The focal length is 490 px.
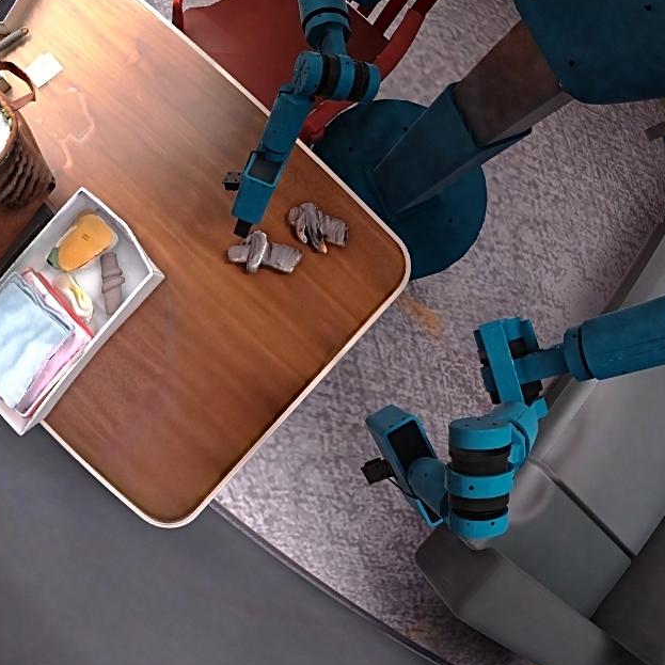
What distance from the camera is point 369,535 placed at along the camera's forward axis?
167.1 centimetres

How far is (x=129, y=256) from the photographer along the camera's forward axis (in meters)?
0.855

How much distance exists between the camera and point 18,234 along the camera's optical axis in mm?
744

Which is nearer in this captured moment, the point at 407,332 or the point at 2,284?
the point at 2,284

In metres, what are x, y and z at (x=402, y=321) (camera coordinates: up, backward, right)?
(0.037, -1.680, 0.241)

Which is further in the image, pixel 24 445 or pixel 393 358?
pixel 393 358

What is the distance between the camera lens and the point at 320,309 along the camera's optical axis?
0.924m

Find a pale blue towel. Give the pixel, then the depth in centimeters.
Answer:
(18, 358), 69.2 centimeters

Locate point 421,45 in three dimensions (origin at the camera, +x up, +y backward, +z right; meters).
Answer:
(1.123, -1.681, 0.330)

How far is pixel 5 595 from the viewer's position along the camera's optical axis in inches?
20.58

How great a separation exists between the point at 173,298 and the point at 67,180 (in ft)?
1.057

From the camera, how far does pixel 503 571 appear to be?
1.236 meters

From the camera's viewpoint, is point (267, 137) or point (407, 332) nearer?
point (267, 137)

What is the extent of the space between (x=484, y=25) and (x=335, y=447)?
1.796 meters

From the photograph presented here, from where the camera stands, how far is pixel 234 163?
89.1 cm

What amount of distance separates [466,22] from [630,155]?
944mm

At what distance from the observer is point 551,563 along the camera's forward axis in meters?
1.397

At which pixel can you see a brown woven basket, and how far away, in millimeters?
[24,185], 659 millimeters

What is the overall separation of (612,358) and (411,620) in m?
1.619
